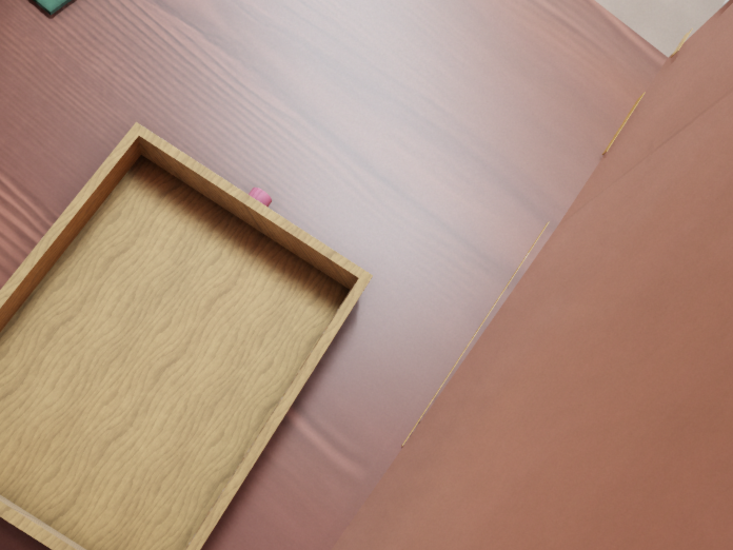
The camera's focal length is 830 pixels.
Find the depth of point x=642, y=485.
From where the picture was taken, point x=642, y=485 is about 24.4 cm away.

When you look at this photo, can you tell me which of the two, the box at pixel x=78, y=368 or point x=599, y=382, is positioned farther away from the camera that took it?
Comparing the box at pixel x=78, y=368 with point x=599, y=382, the object at greater depth is the box at pixel x=78, y=368.

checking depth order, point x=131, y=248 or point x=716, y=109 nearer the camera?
In this photo, of point x=131, y=248 and point x=716, y=109, the one closer to the camera is point x=716, y=109.

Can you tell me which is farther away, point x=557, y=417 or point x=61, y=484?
Of point x=557, y=417 and point x=61, y=484, the more remote from the camera is point x=61, y=484.

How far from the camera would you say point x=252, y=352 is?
The depth of point x=252, y=352 is 62.8 cm.

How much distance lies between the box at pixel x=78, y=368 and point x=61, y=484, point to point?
A straight line from the box at pixel x=78, y=368 to point x=61, y=484 would be 8.1 cm long.

